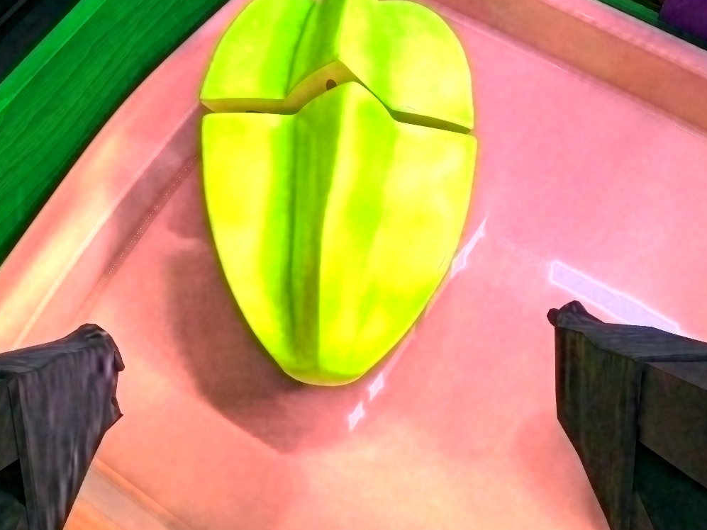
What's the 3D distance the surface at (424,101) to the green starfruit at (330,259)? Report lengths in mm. approximately 37 millimetres
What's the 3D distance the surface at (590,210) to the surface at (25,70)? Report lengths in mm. approximately 114 millimetres
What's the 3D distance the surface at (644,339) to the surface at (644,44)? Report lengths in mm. approximately 109 millimetres
